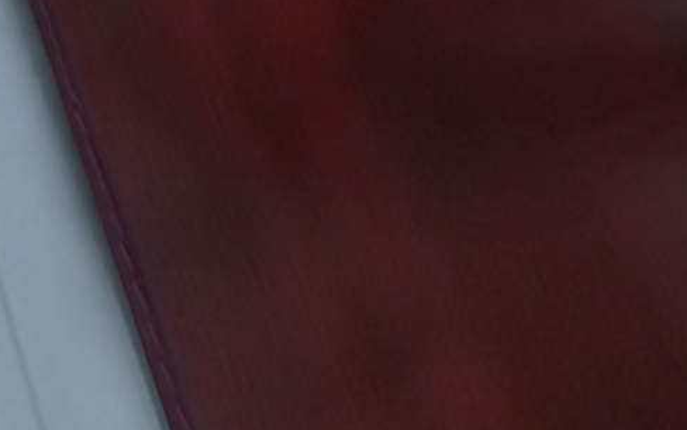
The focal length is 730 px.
The surface at column 676, row 427 has a depth from the camera of 39.6 cm.
From the look of it, the surface at column 154, row 55 is 51.1 cm from the camera.
From the look of it, the surface at column 566, row 199 is 43.5 cm from the camera.
The surface at column 531, row 198 and the surface at column 135, row 113 sit about 26.9 cm from each other.
The real-world distance between the surface at column 109, row 155 and the surface at column 154, row 55 is approximately 7.9 cm.
From where the picture was taken, the surface at column 127, row 57 is about 51.5 cm away.
The image puts the surface at column 135, row 113 at a depth of 50.2 cm.
The distance between the lens and the surface at column 531, row 198 is 43.9 cm.
